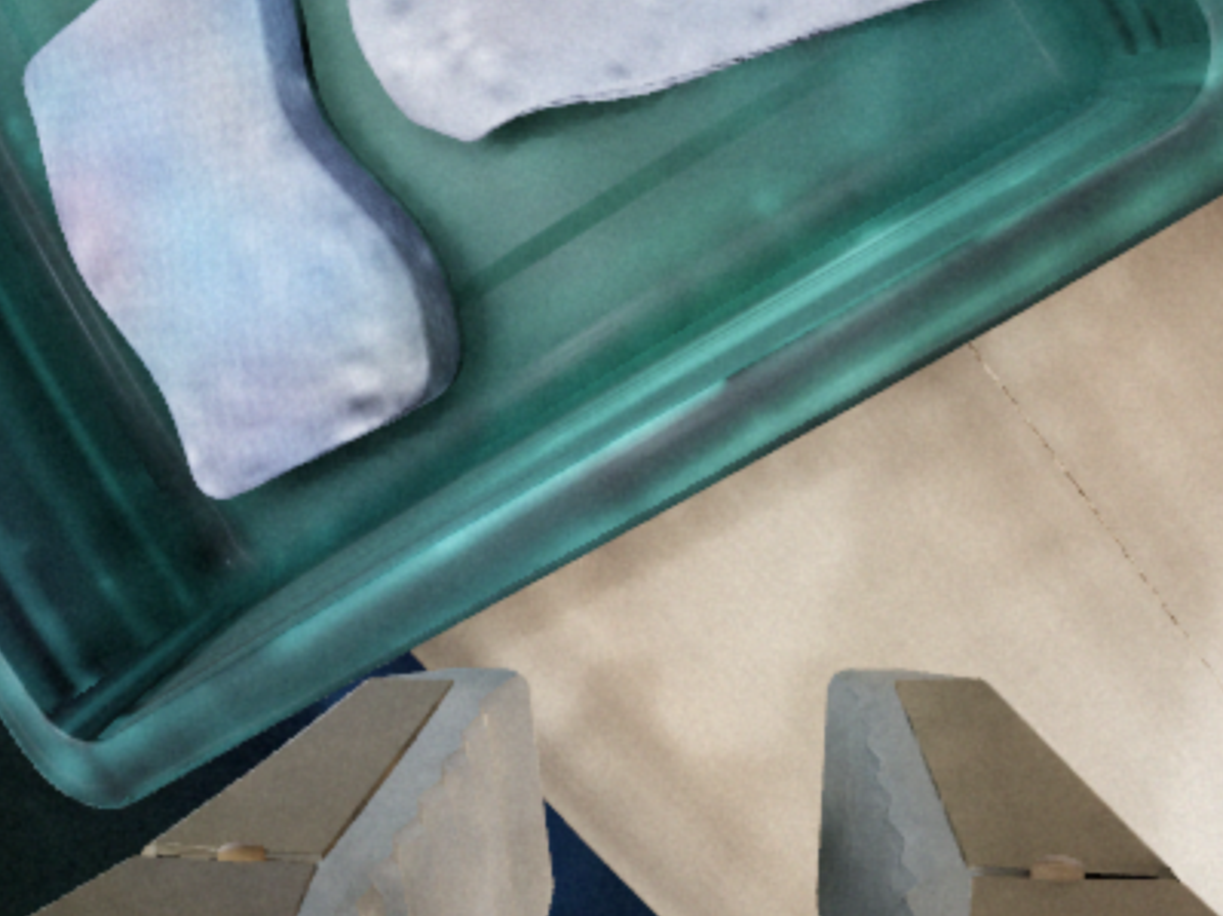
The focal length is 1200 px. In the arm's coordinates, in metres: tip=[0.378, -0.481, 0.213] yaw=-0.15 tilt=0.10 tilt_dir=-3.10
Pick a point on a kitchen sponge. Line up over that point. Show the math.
Kitchen sponge: at (163, 231)
Spot straight below the gripper: (783, 430)
Error right in the picture ≈ -0.130 m
Error up in the picture ≈ 0.045 m
Picture right, in the arm's axes = (cos(yaw), sin(yaw)) = (cos(-0.15), sin(-0.15)) = (0.989, -0.149)
Picture up, in the arm's axes = (-sin(yaw), cos(yaw)) = (0.149, 0.989)
Move = error right × picture right + error up × picture up = -0.130 × (0.989, -0.149) + 0.045 × (0.149, 0.989) = (-0.122, 0.064) m
Target = tip + move = (0.378, -0.481) + (-0.122, 0.064) = (0.256, -0.417) m
Distance to move = √((-0.122)² + 0.064²) = 0.138 m
Lined up before moving (within 0.02 m)? 0.138 ≥ 0.02, so no
